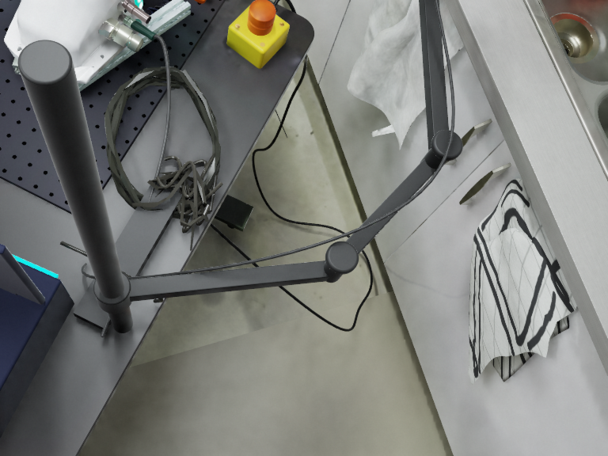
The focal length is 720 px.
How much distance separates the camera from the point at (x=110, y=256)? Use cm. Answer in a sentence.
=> The depth is 68cm.
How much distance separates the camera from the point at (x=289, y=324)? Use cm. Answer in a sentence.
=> The depth is 189cm.
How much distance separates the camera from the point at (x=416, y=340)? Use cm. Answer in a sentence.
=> The depth is 179cm.
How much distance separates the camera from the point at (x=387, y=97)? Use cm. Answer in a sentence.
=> The depth is 158cm.
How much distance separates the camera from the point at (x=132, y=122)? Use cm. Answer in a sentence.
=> The depth is 111cm.
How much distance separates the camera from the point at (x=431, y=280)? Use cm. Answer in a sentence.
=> The depth is 162cm.
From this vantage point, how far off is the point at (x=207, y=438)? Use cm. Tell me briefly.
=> Roughly 176cm.
